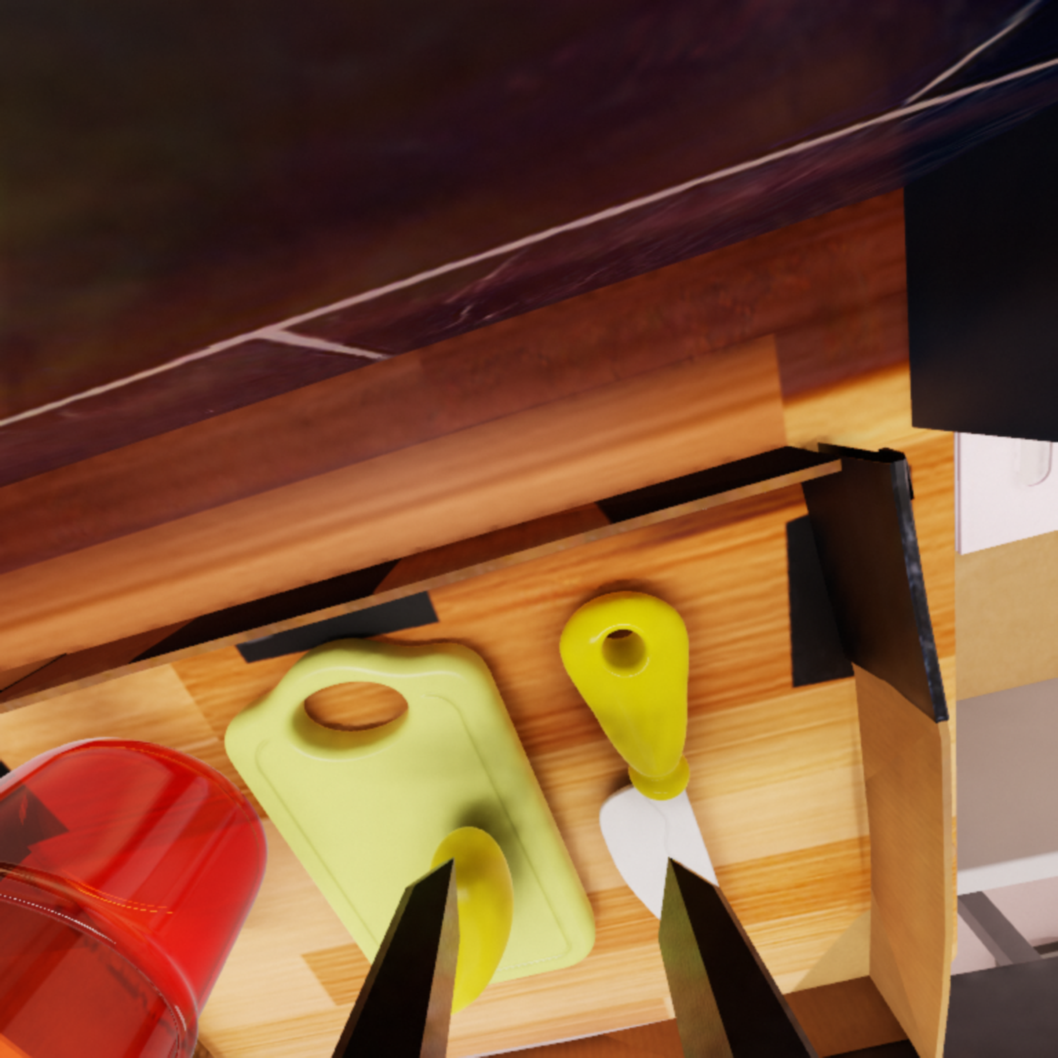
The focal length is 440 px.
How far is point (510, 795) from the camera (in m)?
0.125
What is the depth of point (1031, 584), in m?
0.229
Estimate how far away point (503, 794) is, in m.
0.125
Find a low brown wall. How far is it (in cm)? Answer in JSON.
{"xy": [405, 573], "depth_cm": 10.1}
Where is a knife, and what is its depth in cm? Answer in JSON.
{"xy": [644, 679], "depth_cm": 10.7}
